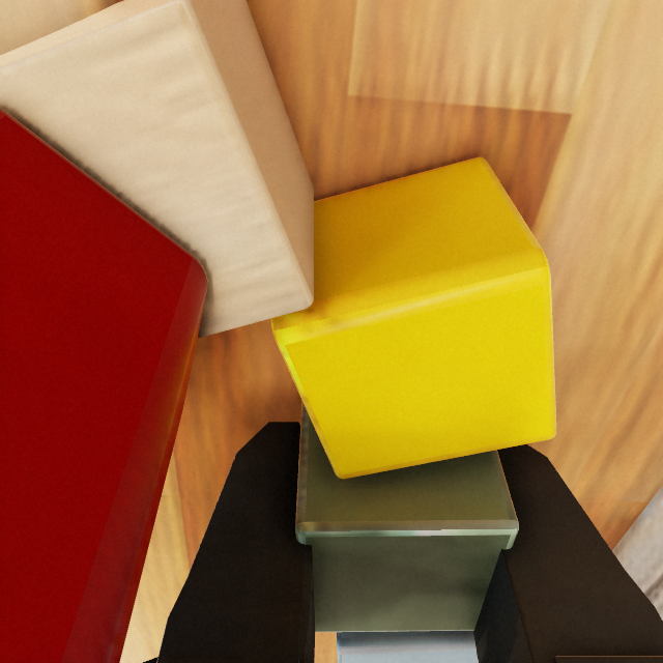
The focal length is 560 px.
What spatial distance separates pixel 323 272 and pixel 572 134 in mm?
42

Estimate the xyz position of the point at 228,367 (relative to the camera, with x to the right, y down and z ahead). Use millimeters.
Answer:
(-19, 6, 102)

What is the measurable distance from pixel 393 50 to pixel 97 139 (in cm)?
4.1

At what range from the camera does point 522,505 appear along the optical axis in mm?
81

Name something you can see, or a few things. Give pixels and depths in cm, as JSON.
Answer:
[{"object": "yellow block", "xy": [443, 326], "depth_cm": 6.0}]

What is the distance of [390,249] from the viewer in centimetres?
6.4

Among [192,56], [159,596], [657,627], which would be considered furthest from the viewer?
[159,596]

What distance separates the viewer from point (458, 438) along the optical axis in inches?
2.80

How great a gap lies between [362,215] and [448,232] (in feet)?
0.043

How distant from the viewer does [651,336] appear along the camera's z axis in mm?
100

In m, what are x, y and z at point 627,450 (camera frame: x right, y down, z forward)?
(0.063, 0.025, 0.120)

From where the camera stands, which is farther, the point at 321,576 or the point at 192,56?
the point at 321,576

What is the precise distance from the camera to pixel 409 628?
0.089 m

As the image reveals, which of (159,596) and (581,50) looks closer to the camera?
(581,50)

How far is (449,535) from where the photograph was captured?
0.073 m

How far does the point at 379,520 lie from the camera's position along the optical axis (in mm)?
73

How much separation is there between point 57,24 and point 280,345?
4.8 centimetres

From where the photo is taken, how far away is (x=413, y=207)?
2.77 inches
